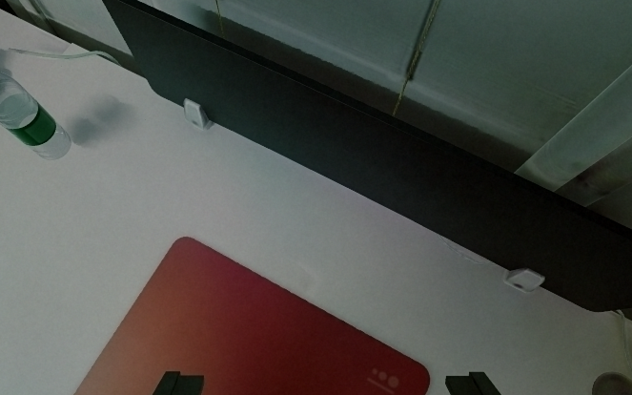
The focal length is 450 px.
Find the distance between the dark grey desk divider at (572, 254) and the camera. Answer in inches. Leave out the unit.
Answer:
22.6
Find the distance between the point at (277, 149) and the camera. Answer in inches. Leave out the unit.
Answer:
29.7
Find the distance between the point at (105, 375) and the camera. Answer in inches. Leave out the unit.
Answer:
25.4
Find the distance between the clear water bottle at (18, 109) and the camera. Answer in inches. Leave out the unit.
Answer:
24.8
Find the distance between the point at (118, 338) and the camera. Answer in inches. Leave out the unit.
Answer:
26.1
Find the distance between the point at (189, 36) and the camera. Answer in inches. Leave out the unit.
Answer:
22.3
